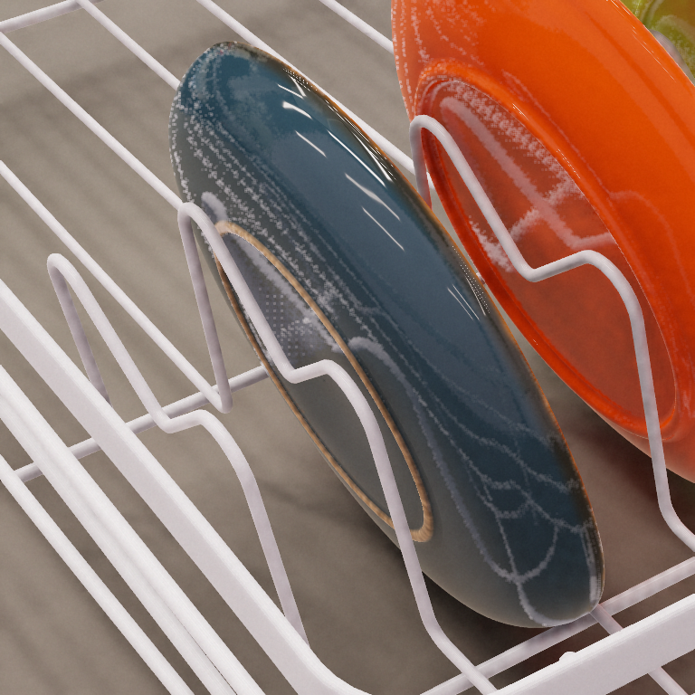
Question: From the camera, how far is the white wire dish rack seen at column 117, row 536? Reply in plain English.
Answer: Depth: 0.405 meters.

Question: Is the spot at column 280, row 570 less than 0.2 meters away from where the picture was taken?
Answer: no

Question: What's the camera's distance to the spot at column 602, row 681? Reply in plain English.
Answer: Looks like 0.334 meters.

Question: I'm checking: the spot at column 293, row 563 further than 0.2 meters from the camera?
Answer: yes

Question: Can you estimate how far the spot at column 293, row 563 is from the white wire dish rack seen at column 117, row 536? Reply in plain English.
Answer: I'd say 0.117 meters.

Question: Camera-to-spot at column 637, row 295 range? Reply in plain English.
Answer: Close to 0.453 meters.

Question: Looking at this photo, what's the depth of the spot at column 233, row 189? Reply in plain English.
Answer: The depth is 0.440 meters.

Question: Give the depth of the spot at column 342, row 34 relative to the camera. Reply in plain English.
Answer: The camera is 0.706 meters from the spot at column 342, row 34.

